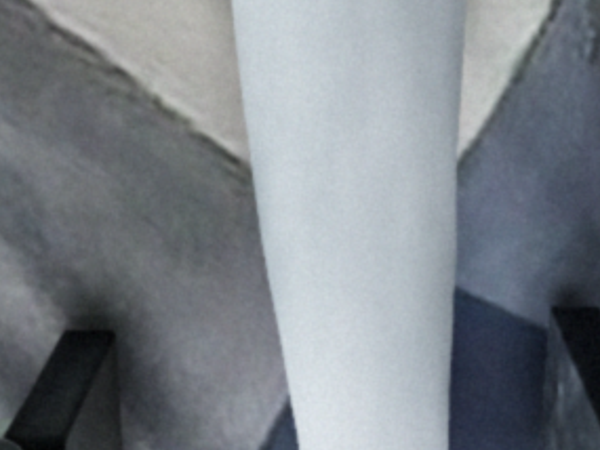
Input: Can you tell how far point 598,221 is from the camera?
Options: 226 millimeters | 139 millimeters | 85 millimeters | 52 millimeters
Output: 139 millimeters
Input: Find the distance between point 133,91 and the camera.
Options: 476 millimeters | 248 millimeters | 129 millimeters
Output: 129 millimeters
Input: Is point 28,127 less than 60 millimeters away from where the picture was taken?
Options: No | Yes
Output: No
Input: Estimate the distance from the camera to point 127,93.
Options: 129 millimeters | 65 millimeters | 16 millimeters | 33 millimeters
Output: 129 millimeters
Input: From the camera, how far is point 15,152?
Options: 135 millimeters | 278 millimeters
Output: 135 millimeters
Input: Checking: how far is point 142,230 from my camera right now?
Options: 69 millimeters | 132 millimeters
Output: 132 millimeters
Input: How far is point 485,160 from me, looking through this camera?
Options: 76 millimeters | 127 millimeters
Output: 127 millimeters
